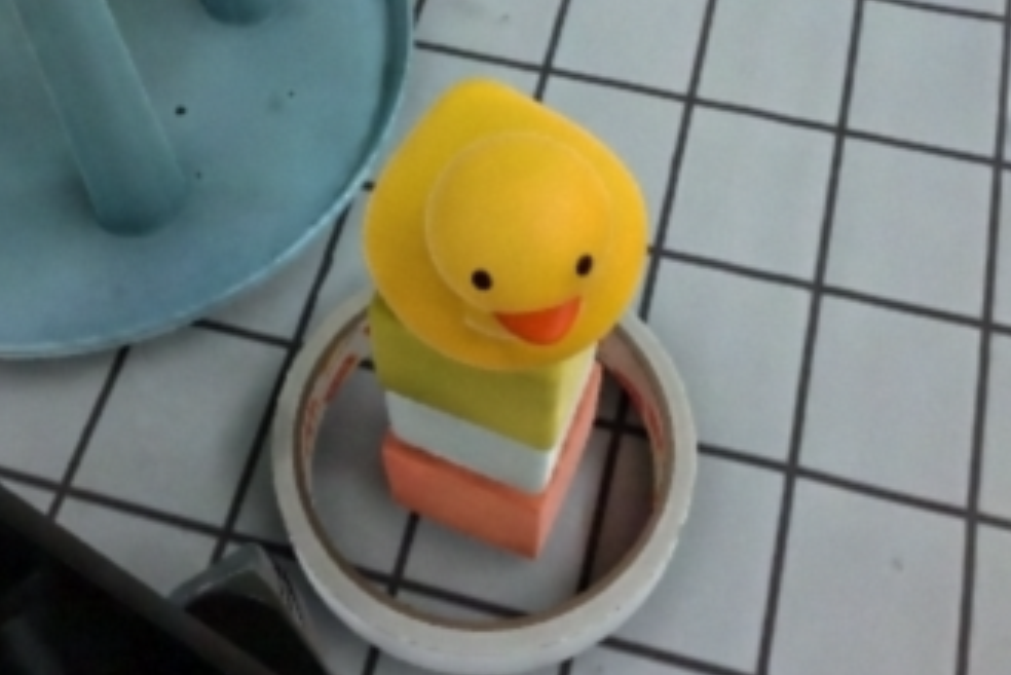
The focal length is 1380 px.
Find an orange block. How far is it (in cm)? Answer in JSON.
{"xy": [485, 519], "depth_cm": 28.7}
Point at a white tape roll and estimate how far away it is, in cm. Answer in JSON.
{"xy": [420, 648], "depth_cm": 27.3}
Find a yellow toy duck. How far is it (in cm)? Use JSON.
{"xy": [460, 198], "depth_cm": 19.4}
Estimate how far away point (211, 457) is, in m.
0.313
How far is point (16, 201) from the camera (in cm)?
35.0
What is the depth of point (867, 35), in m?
0.373
